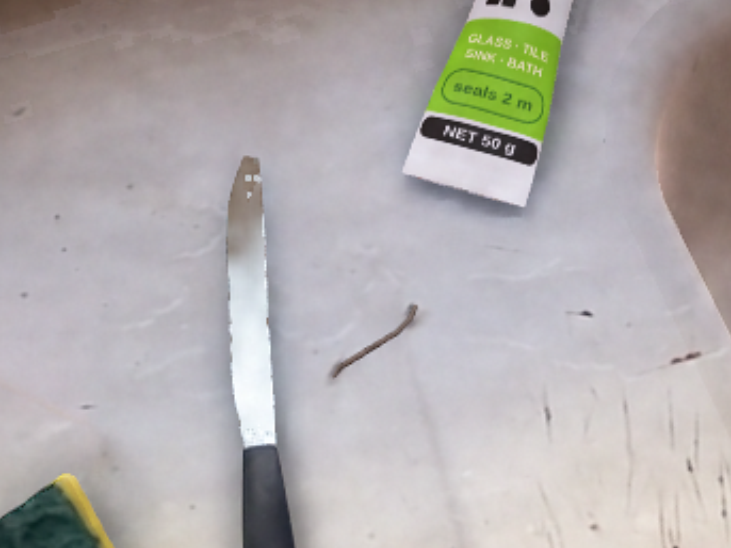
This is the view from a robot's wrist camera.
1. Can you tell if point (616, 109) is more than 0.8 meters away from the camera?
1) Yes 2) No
2
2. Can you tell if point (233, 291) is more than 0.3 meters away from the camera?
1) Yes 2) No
1
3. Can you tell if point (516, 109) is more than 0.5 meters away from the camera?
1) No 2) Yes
1
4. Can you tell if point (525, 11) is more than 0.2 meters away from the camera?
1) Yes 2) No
1
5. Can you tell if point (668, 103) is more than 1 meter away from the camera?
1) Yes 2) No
2
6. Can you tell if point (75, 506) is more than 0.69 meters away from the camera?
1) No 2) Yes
1
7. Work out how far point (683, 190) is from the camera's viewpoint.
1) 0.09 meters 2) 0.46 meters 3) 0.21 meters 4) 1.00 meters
2
